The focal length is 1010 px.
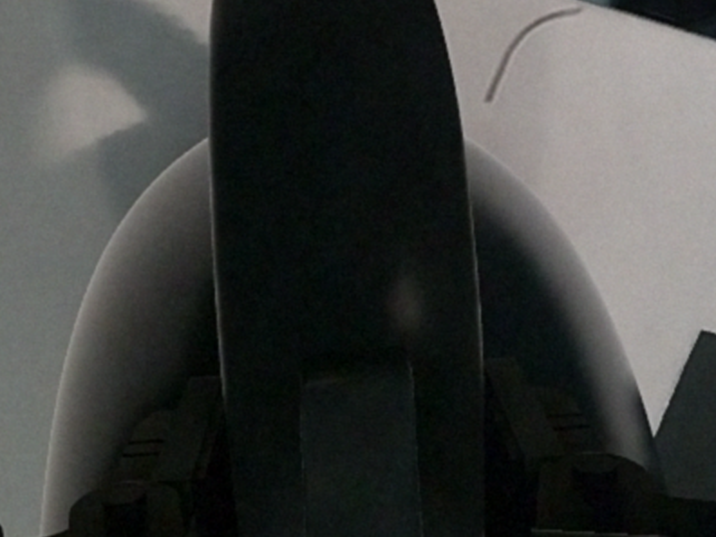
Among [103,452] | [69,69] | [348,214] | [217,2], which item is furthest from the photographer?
[69,69]

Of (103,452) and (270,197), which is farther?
(103,452)

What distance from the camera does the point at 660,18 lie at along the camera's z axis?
1.020 metres

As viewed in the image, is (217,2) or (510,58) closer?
(217,2)

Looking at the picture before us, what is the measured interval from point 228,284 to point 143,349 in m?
0.077

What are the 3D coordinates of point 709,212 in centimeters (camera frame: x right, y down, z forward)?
(12.9, -2.1, 37.2)

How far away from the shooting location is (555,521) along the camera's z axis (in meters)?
0.105

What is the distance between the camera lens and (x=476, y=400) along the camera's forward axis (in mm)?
136

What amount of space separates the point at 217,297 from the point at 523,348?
79 millimetres

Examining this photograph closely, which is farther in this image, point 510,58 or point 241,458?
point 510,58

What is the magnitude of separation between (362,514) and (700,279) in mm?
281

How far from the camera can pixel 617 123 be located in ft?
1.180

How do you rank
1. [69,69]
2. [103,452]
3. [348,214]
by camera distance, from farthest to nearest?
[69,69], [103,452], [348,214]

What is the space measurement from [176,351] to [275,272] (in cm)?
7.2

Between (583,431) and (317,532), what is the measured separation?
3.8 cm

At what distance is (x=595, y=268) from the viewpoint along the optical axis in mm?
378

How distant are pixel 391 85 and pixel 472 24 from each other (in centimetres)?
22.4

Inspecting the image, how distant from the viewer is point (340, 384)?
0.407 ft

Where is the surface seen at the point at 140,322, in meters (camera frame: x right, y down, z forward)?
(-0.045, 0.011, 0.210)

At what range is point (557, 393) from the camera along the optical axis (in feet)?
0.490

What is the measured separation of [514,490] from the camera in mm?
122

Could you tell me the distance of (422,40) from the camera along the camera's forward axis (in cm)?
13.9

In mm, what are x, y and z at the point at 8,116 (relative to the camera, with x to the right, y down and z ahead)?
(-122, -53, 349)
